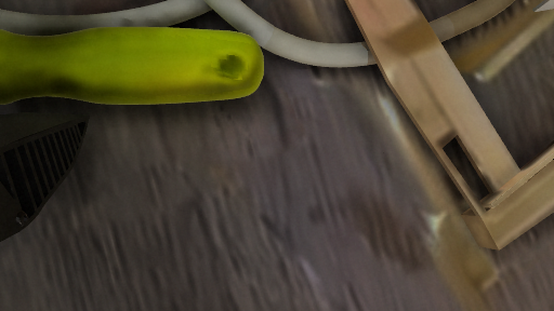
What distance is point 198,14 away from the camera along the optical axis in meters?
0.201

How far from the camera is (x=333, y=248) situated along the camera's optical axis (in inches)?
8.18

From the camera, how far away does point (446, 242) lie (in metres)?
0.214

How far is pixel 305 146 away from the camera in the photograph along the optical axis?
209mm

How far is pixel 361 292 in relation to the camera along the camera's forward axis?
208 millimetres

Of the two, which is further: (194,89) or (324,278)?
(324,278)

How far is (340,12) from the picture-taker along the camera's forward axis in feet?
0.702

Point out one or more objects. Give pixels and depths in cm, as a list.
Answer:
- yellow-green screwdriver [71, 55]: 17.5 cm

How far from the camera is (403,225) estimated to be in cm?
21.2

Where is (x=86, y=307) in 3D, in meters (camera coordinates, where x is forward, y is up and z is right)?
(0.194, -0.053, -0.066)

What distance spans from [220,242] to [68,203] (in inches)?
2.15

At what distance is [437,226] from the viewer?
214 mm

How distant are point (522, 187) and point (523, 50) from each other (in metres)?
0.058

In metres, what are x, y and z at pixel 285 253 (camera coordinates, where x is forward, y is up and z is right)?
(0.205, -0.036, 0.003)

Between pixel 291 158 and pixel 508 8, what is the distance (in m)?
0.106

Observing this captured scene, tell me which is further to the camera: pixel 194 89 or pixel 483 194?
pixel 483 194

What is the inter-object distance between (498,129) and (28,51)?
0.171m
